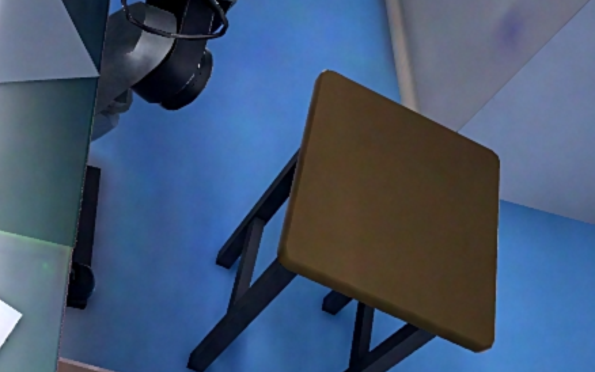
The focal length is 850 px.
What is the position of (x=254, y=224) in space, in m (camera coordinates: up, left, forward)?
(-0.070, 0.078, 1.521)

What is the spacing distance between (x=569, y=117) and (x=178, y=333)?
0.998 metres

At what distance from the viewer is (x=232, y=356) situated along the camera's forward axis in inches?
61.28

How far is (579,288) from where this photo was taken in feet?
6.979

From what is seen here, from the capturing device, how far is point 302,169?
122.1 centimetres

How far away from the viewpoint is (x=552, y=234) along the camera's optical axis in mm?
2197

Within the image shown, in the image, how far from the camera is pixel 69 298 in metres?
1.440

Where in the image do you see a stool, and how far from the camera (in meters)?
[412, 245], 1.236 meters

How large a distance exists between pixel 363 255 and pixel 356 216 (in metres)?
0.065

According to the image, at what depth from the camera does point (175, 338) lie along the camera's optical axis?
1521 mm

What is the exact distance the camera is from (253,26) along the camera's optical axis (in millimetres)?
2115

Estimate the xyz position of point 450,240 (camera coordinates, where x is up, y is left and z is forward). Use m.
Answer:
(-0.083, -0.224, 1.278)

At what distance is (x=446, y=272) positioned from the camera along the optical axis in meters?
1.237
